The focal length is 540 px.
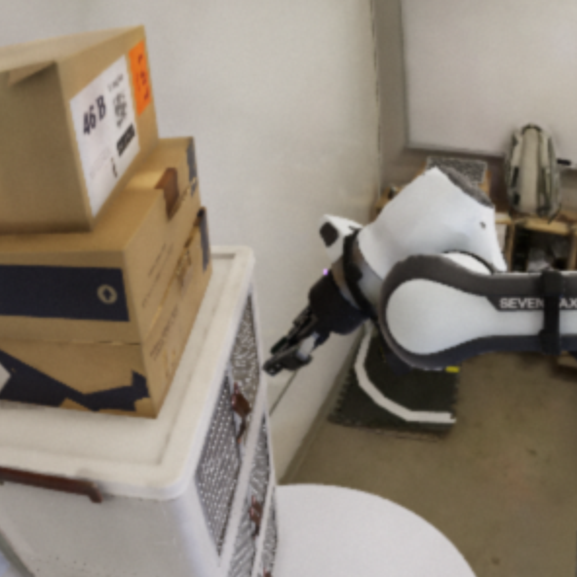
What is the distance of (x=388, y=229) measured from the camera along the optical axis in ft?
1.799

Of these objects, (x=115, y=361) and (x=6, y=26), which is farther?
(x=6, y=26)

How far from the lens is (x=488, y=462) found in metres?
2.299

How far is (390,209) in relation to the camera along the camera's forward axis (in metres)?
0.552

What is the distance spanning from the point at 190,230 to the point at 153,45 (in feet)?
1.769

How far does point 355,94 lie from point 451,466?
1.710 meters

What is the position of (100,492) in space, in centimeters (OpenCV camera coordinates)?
(-18.4, 20.3, 49.0)

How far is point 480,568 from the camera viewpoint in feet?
6.080

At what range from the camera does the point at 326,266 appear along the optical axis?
7.346ft

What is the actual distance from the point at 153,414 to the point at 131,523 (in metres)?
0.122

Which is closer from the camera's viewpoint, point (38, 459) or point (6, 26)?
point (38, 459)

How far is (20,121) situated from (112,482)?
347mm

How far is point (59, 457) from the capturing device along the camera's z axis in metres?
0.504

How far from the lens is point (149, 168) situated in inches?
24.08

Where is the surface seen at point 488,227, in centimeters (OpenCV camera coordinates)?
(19.8, -6.1, 51.2)

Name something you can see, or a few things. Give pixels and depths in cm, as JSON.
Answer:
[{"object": "cardboard box", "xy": [24, 168], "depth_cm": 44.0}]

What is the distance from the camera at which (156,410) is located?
1.845 ft
